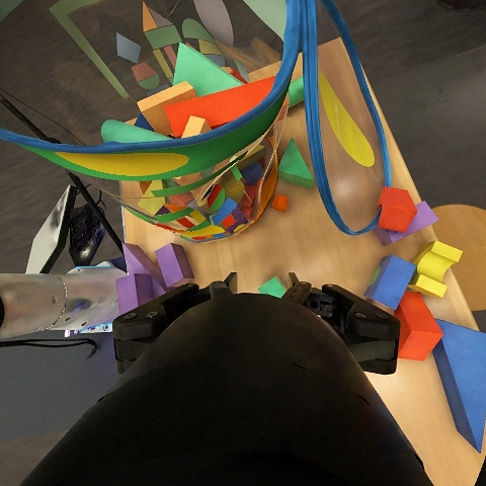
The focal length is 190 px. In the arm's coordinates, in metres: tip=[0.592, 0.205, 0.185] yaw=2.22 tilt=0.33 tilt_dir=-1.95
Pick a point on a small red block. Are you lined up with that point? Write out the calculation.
Small red block: at (394, 212)
Going straight down, the gripper lands at: (281, 279)
Gap right in the image ≈ 0.172 m
Gap up in the image ≈ 0.096 m
Image right, in the arm's axes = (cos(yaw), sin(yaw)) = (cos(2.22), sin(2.22)) = (-0.605, 0.797)
Image up, in the arm's axes = (-sin(yaw), cos(yaw)) = (-0.797, -0.605)
Move = gap right · image right + gap up · image up = 0.172 · (-0.605, 0.797) + 0.096 · (-0.797, -0.605) = (-0.181, 0.079) m
New position = tip + move = (0.592, 0.205) + (-0.181, 0.079) = (0.411, 0.284) m
Distance to move = √((-0.181)² + 0.079²) = 0.197 m
Lined up (within 0.02 m)? 0.197 ≥ 0.02, so no
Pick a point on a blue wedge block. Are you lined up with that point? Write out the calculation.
Blue wedge block: at (455, 352)
Going straight down, the gripper lands at: (281, 279)
Gap right in the image ≈ 0.242 m
Gap up in the image ≈ -0.098 m
Image right, in the arm's axes = (cos(yaw), sin(yaw)) = (cos(2.22), sin(2.22)) = (-0.605, 0.797)
Image up, in the arm's axes = (-sin(yaw), cos(yaw)) = (-0.797, -0.605)
Move = gap right · image right + gap up · image up = 0.242 · (-0.605, 0.797) + (-0.098) · (-0.797, -0.605) = (-0.068, 0.252) m
New position = tip + move = (0.592, 0.205) + (-0.068, 0.252) = (0.524, 0.457) m
Distance to move = √((-0.068)² + 0.252²) = 0.261 m
Lined up (within 0.02 m)? 0.261 ≥ 0.02, so no
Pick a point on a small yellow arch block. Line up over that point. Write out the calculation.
Small yellow arch block: at (441, 256)
Going straight down, the gripper lands at: (281, 279)
Gap right in the image ≈ 0.245 m
Gap up in the image ≈ 0.034 m
Image right, in the arm's axes = (cos(yaw), sin(yaw)) = (cos(2.22), sin(2.22)) = (-0.605, 0.797)
Image up, in the arm's axes = (-sin(yaw), cos(yaw)) = (-0.797, -0.605)
Move = gap right · image right + gap up · image up = 0.245 · (-0.605, 0.797) + 0.034 · (-0.797, -0.605) = (-0.175, 0.175) m
New position = tip + move = (0.592, 0.205) + (-0.175, 0.175) = (0.417, 0.380) m
Distance to move = √((-0.175)² + 0.175²) = 0.247 m
Lined up before the move (within 0.02 m)? 0.247 ≥ 0.02, so no
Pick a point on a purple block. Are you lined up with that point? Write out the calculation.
Purple block: at (174, 268)
Going straight down, the gripper lands at: (281, 279)
Gap right in the image ≈ -0.194 m
Gap up in the image ≈ 0.021 m
Image right, in the arm's axes = (cos(yaw), sin(yaw)) = (cos(2.22), sin(2.22)) = (-0.605, 0.797)
Image up, in the arm's axes = (-sin(yaw), cos(yaw)) = (-0.797, -0.605)
Move = gap right · image right + gap up · image up = -0.194 · (-0.605, 0.797) + 0.021 · (-0.797, -0.605) = (0.101, -0.167) m
New position = tip + move = (0.592, 0.205) + (0.101, -0.167) = (0.693, 0.038) m
Distance to move = √(0.101² + (-0.167)²) = 0.195 m
Lined up (within 0.02 m)? 0.195 ≥ 0.02, so no
